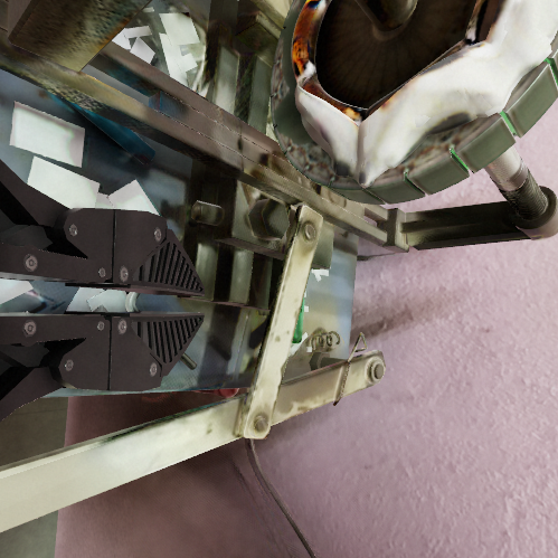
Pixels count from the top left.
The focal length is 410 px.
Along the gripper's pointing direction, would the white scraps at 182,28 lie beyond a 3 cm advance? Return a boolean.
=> false
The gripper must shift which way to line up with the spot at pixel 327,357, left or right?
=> Easy: right.
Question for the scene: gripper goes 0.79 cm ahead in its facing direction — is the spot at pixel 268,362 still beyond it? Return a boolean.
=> true
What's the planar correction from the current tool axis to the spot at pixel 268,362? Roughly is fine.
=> 4 cm to the right and 3 cm down, then it's aligned.
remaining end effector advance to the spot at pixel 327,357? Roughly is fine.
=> Around 12 cm to go.
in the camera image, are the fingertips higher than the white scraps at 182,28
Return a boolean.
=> False.
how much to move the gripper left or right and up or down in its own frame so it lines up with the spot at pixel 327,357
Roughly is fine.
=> In the gripper's own frame, pointing the fingers straight at the spot at pixel 327,357 calls for a shift of 7 cm to the right and 4 cm down.
